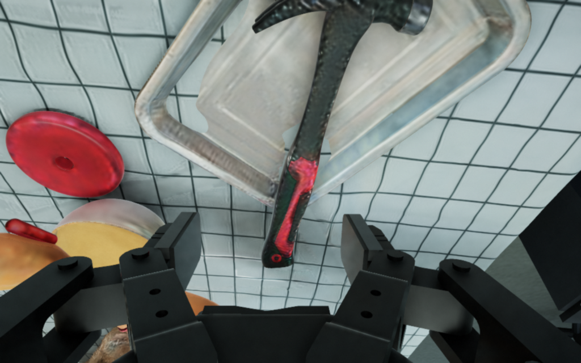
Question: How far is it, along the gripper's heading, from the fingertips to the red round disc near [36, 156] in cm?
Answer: 17.3

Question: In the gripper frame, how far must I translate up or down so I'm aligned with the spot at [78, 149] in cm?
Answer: up by 0.8

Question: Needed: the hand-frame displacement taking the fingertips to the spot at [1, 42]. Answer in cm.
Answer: left by 19.6; up by 9.2; forward by 13.7

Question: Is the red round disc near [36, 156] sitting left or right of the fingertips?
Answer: left

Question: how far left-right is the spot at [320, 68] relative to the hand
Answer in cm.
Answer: right by 3.2

